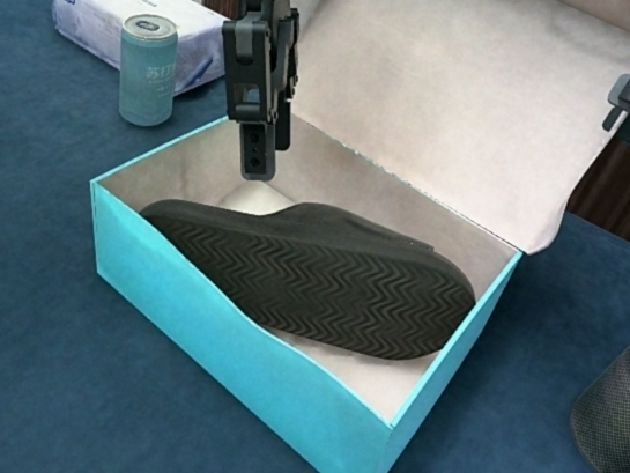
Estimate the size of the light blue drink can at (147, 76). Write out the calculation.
True size ≈ 12.2 cm
Edges: (147, 125), (149, 14)
Size in the image = √((149 - 147)² + (125 - 14)²) = 111 px
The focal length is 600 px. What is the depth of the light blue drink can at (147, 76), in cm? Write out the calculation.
Distance = focal length · true size / size in the image = 600 · 12.2 / 111 = 65.9 cm
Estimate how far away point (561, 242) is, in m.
0.663
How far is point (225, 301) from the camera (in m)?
0.395
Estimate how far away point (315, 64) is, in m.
0.579
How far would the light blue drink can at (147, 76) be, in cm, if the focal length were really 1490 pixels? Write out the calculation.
Distance = focal length · true size / size in the image = 1490 · 12.2 / 111 = 163.8 cm
